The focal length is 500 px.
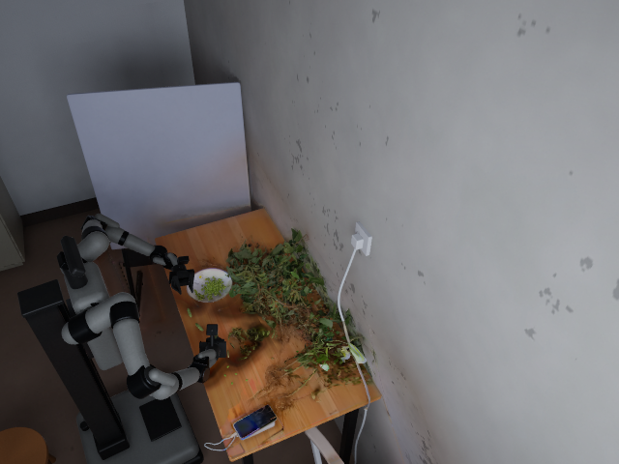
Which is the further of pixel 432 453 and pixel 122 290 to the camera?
pixel 122 290

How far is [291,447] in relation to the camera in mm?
2513

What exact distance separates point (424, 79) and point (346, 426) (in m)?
1.540

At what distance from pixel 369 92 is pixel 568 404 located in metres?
0.889

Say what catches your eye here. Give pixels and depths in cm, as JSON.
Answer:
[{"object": "white round plate", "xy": [217, 273], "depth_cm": 232.7}, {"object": "soybean plants", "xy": [305, 360], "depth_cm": 193.2}, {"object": "phone", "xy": [252, 422], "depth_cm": 178.9}]

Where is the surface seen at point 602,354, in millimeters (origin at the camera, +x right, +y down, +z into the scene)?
(520, 217, 903)

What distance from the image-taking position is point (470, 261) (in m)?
1.179

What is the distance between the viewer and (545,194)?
3.019 feet

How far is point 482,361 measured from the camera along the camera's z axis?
124.9 centimetres

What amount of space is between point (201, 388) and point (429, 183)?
1994 millimetres

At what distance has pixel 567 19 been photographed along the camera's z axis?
0.784m

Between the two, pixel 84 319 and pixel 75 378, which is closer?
pixel 84 319

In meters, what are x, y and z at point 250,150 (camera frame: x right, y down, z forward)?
(-0.313, -0.436, 2.669)

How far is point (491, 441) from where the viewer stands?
1.309m

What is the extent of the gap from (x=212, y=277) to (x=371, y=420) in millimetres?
938

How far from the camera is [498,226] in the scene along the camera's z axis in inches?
41.64

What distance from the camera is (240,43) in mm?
2328

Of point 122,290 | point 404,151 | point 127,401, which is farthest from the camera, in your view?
point 122,290
